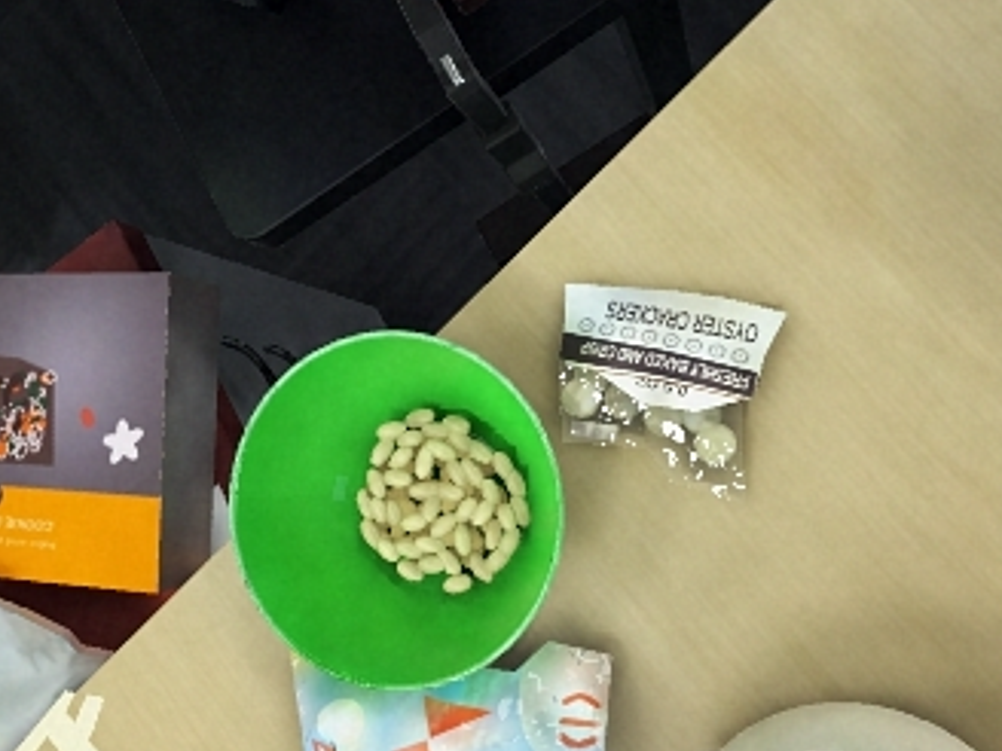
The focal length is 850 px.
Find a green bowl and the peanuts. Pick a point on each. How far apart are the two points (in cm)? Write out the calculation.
Green bowl: pixel (310, 438), depth ≈ 41.9 cm
Peanuts: pixel (475, 505), depth ≈ 41.5 cm
Offset in the image plane ≈ 8.7 cm
Depth offset = 41.9 - 41.5 = 0.4 cm
Straight-line distance = √(offset in the image plane² + depth offset²) = √(8.7² + 0.4²) = 8.7 cm
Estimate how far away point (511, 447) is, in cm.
42.3
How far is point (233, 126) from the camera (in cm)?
49.2
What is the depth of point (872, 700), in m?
0.389
